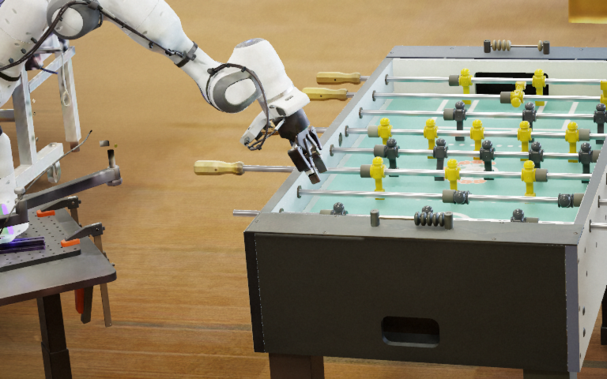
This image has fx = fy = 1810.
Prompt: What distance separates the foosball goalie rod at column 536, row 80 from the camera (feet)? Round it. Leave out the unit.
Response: 16

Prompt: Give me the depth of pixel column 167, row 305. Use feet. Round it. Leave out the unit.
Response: 19

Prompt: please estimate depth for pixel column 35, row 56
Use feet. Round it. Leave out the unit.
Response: 19

